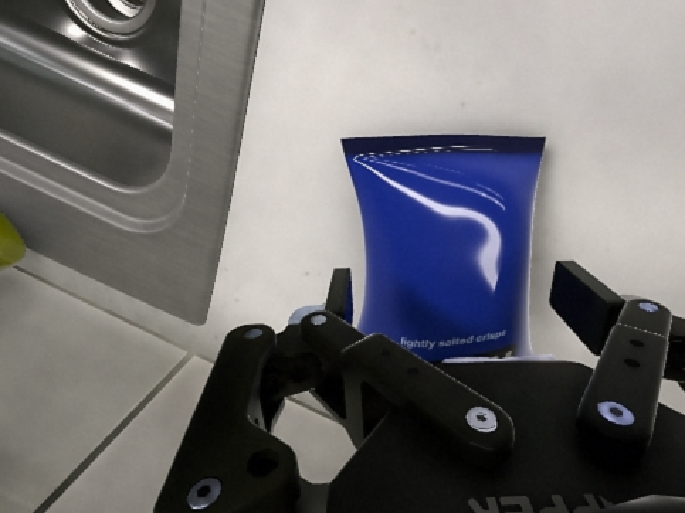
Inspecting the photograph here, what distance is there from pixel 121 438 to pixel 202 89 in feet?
0.834

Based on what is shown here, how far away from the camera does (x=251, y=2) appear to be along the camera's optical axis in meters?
0.202

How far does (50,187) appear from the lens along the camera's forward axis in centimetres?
32.2

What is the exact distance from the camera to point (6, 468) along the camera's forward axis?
0.258 metres

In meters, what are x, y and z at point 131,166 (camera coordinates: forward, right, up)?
(0.332, -0.177, 0.077)

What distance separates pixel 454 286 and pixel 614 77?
0.415 ft

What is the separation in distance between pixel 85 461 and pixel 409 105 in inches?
12.52

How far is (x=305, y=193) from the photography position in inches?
9.82

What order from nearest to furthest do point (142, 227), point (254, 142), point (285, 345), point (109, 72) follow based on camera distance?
point (285, 345)
point (254, 142)
point (142, 227)
point (109, 72)

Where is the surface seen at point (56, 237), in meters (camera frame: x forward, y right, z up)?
(0.342, -0.243, 0.017)

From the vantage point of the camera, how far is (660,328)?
0.093 meters

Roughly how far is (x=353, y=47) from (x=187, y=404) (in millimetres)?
298

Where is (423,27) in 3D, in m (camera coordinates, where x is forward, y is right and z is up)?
(0.184, 0.042, 0.116)

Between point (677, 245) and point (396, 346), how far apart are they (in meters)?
0.201

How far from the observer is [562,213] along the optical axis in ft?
0.661

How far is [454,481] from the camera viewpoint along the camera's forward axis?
0.064 metres

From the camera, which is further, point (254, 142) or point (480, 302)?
point (254, 142)

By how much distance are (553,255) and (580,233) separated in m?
0.020

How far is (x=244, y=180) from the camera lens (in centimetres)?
26.0

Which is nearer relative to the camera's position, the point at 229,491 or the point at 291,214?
the point at 229,491

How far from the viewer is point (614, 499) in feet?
0.189

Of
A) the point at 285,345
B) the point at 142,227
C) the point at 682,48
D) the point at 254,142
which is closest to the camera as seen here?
the point at 285,345

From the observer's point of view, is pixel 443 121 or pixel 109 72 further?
pixel 109 72
